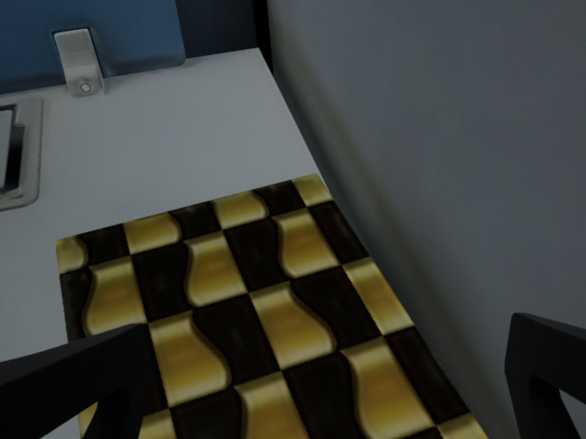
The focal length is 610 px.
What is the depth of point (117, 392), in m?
0.116
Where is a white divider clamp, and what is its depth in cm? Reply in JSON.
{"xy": [80, 69], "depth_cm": 52.8}
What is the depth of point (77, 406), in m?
0.095
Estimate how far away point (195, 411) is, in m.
0.251
